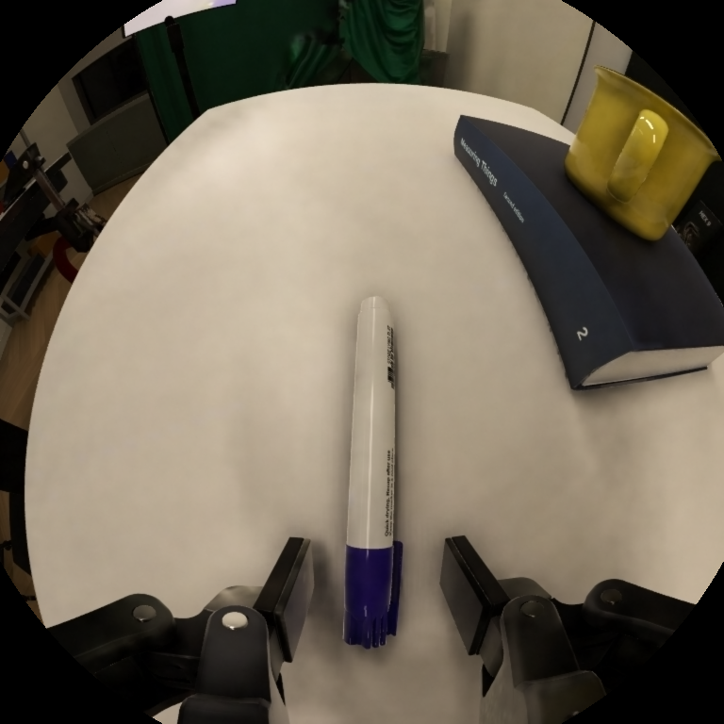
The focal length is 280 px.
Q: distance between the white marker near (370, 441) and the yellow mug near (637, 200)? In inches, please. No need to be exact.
7 inches.
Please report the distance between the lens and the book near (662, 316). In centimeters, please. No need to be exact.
8 centimeters.
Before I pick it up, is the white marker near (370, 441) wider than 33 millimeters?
No.
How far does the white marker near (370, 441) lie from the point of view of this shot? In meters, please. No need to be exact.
0.09 meters.
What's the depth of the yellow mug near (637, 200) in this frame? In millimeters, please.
86 millimeters.
